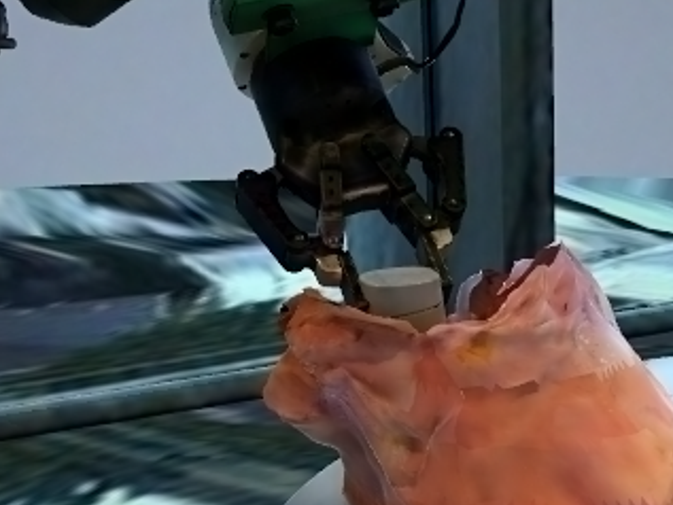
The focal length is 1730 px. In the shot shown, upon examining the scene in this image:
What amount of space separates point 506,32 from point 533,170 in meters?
0.149

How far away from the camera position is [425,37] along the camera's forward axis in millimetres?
1928

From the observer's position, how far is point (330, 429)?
100.4 cm

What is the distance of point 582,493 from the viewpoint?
93.0cm

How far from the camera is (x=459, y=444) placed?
0.932m

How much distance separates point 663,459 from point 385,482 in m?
0.161

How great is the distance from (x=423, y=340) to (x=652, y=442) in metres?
0.141

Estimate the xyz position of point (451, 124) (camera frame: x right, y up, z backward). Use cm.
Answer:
(12.6, 14.1, -190.3)

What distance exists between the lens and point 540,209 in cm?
182.0

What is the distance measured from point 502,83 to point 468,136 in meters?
0.108

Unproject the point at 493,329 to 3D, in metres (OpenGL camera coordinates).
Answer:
(0.084, -0.042, -0.923)

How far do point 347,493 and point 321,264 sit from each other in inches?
6.18

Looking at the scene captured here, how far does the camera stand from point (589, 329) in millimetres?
960

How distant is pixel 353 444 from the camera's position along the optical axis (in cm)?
100.9

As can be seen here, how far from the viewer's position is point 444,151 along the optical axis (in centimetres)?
100.5

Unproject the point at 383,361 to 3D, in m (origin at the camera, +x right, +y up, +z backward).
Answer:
(0.026, -0.060, -0.944)

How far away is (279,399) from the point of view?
0.997 meters
